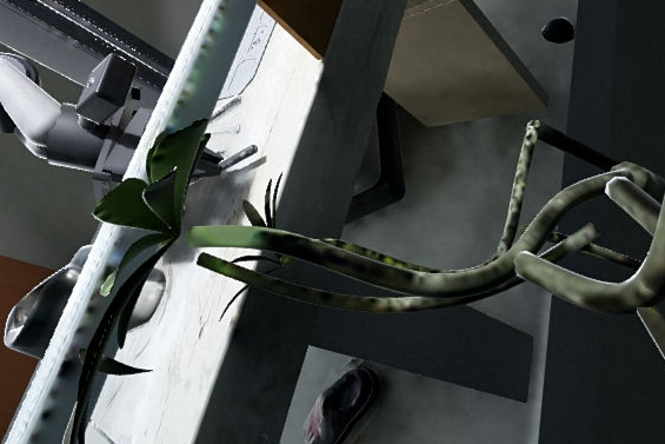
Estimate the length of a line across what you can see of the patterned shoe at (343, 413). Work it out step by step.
True span: about 8.7 cm
Edges: (320, 394), (356, 424)
Span in pixels = sqrt((356 - 320)^2 + (424 - 394)^2) = 47 px
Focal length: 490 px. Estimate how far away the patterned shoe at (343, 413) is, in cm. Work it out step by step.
Distance from the camera = focal length * true span / span in pixels = 490 * 8.7 / 47 = 90.7 cm
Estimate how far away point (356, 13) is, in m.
0.512
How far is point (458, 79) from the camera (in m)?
0.942
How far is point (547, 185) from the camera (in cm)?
88.5
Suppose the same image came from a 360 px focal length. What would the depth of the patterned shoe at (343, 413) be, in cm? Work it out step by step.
Distance from the camera = focal length * true span / span in pixels = 360 * 8.7 / 47 = 66.6 cm
